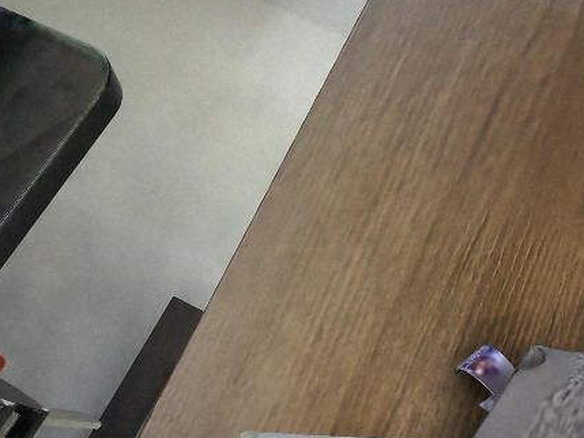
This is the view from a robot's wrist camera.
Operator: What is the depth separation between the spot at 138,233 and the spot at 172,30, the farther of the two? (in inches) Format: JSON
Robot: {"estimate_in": 6.6}
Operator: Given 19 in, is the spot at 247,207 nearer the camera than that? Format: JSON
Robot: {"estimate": false}
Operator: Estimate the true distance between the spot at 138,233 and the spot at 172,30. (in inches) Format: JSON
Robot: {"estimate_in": 17.6}
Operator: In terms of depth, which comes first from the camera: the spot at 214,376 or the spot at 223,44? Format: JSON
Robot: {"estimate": "spot at 214,376"}
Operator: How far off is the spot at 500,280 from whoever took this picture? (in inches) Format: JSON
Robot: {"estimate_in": 10.0}
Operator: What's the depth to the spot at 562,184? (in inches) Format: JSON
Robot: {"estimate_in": 10.7}
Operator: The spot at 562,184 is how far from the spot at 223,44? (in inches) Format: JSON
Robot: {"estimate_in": 39.6}
